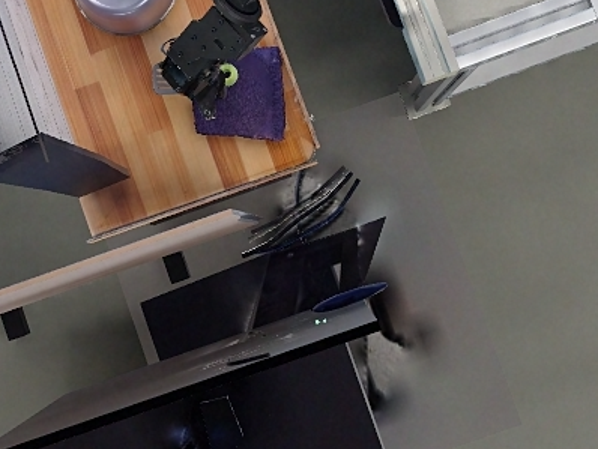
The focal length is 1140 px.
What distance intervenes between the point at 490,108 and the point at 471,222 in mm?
179

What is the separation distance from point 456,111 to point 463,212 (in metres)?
0.156

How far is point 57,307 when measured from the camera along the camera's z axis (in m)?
1.773

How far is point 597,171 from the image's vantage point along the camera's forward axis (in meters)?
1.764

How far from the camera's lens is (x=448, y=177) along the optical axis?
176.7 centimetres

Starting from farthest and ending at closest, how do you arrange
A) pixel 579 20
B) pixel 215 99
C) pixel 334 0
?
pixel 334 0
pixel 579 20
pixel 215 99

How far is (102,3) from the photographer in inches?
47.36

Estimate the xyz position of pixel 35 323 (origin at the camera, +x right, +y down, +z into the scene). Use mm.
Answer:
(-411, 155, 1774)

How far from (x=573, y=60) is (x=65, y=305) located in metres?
0.873

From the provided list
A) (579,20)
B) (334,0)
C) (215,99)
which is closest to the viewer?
(215,99)

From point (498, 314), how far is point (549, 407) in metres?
0.159

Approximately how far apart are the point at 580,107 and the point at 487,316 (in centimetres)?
35.1

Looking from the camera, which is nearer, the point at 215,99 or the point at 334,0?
the point at 215,99

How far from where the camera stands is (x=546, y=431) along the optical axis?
5.785ft

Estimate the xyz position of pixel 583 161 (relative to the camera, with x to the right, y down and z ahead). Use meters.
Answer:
(0.436, -0.097, 1.764)

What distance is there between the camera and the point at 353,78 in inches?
69.66

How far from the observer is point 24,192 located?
1775 mm

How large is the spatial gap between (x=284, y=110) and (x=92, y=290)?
0.652 m

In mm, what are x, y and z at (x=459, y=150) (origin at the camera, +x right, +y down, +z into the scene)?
(247, -114, 1767)

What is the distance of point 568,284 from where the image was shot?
5.787ft

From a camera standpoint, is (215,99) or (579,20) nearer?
(215,99)

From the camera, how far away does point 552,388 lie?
1763mm
